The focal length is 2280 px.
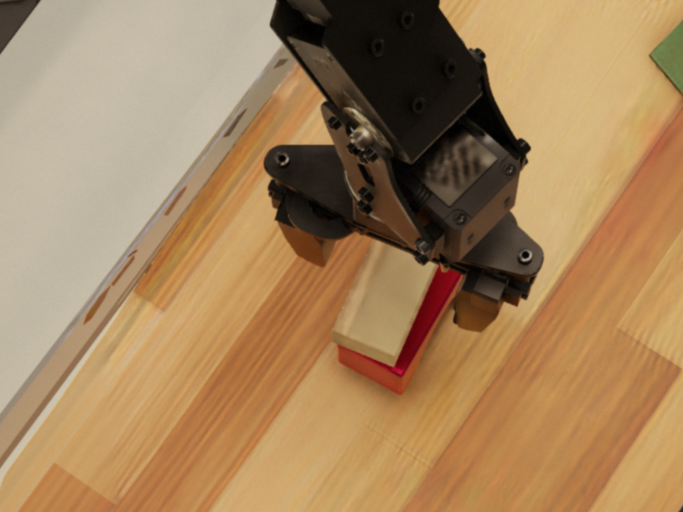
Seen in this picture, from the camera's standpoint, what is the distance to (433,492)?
873 millimetres

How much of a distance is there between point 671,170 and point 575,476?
131mm

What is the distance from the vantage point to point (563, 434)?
879 millimetres

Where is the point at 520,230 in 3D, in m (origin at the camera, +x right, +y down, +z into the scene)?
(0.061, -0.008, 0.775)

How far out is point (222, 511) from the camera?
2.856 feet

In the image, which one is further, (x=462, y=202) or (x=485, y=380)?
(x=485, y=380)

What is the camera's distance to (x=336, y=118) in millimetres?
672

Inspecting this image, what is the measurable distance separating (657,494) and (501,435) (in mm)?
63

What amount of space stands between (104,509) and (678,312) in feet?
0.773

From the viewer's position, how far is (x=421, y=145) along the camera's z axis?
0.667 m

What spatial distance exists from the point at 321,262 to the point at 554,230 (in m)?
0.117

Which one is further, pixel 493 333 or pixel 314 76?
pixel 493 333

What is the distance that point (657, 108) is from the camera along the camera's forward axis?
92.0 cm

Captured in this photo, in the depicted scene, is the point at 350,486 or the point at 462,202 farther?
the point at 350,486

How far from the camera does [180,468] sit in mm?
876

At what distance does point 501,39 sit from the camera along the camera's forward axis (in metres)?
0.929

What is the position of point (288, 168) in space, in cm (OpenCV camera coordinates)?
(-1.8, -3.0, 78.4)
